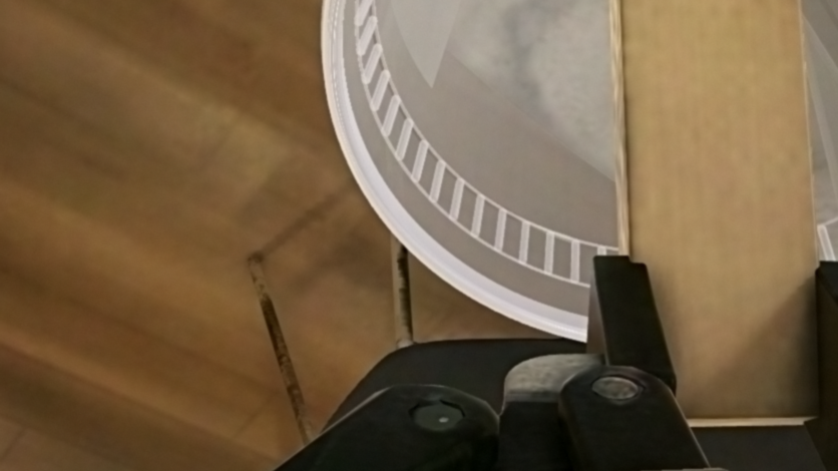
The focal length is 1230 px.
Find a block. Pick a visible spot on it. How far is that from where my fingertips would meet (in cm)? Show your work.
Where the fingertips would meet: at (716, 323), depth ≈ 17.2 cm
Block: at (704, 223), depth ≈ 16.5 cm
Forward = object depth - fingertip depth = 16.5 - 17.2 = -0.7 cm
Right of the fingertips ≈ -0.3 cm
Down from the fingertips ≈ -1.4 cm
Distance = √(forward² + right² + down²) = √((-0.7)² + (-0.3)² + (-1.4)²) = 1.6 cm
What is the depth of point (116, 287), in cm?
144.9
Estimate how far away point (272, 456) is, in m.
1.667
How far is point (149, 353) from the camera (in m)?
1.527
